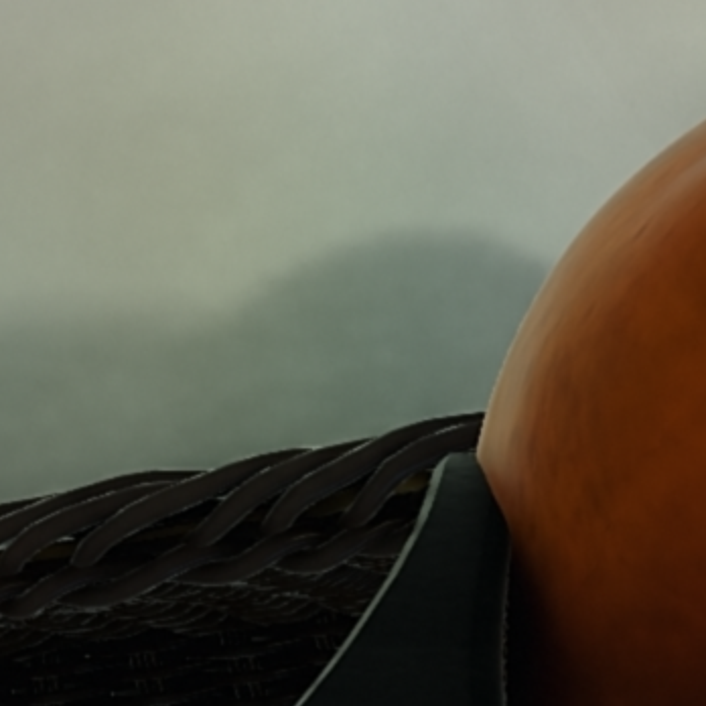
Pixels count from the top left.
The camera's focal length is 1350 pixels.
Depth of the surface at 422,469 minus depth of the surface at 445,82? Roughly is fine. -3 inches
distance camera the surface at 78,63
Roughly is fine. 11 inches
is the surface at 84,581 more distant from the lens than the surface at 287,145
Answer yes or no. No
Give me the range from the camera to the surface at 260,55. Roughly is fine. 11 inches
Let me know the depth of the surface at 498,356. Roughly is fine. 11 inches
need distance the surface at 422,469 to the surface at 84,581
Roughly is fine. 2 inches
